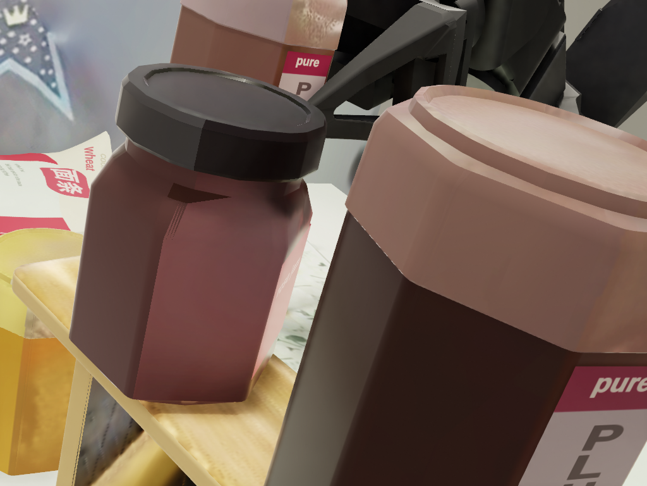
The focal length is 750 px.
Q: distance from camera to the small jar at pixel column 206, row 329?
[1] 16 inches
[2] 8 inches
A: 2
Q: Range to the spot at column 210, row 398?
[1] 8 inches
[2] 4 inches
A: 1
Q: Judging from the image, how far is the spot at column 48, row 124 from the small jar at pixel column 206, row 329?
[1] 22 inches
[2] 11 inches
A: 1
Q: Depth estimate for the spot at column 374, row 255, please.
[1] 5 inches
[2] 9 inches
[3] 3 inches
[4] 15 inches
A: 1
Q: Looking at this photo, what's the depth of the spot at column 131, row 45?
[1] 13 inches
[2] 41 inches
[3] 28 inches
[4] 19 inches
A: 3
